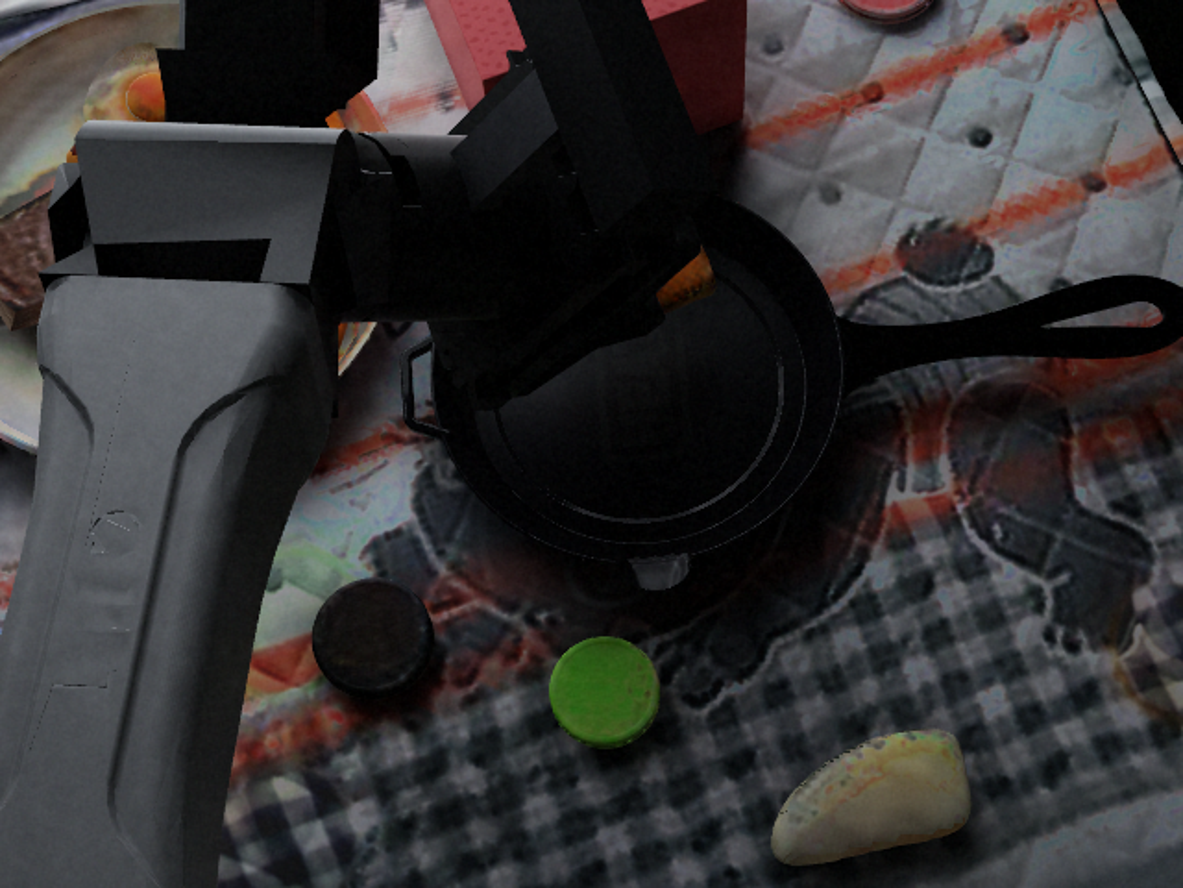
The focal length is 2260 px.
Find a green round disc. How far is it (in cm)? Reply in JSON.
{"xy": [614, 687], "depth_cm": 80.3}
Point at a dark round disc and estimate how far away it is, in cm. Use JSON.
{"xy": [363, 622], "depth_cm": 81.5}
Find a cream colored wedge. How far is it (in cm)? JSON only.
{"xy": [891, 776], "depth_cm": 78.0}
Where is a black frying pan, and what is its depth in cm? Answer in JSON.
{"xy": [692, 483], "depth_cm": 82.9}
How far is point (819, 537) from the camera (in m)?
0.83
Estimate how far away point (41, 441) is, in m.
0.52
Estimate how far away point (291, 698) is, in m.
0.82
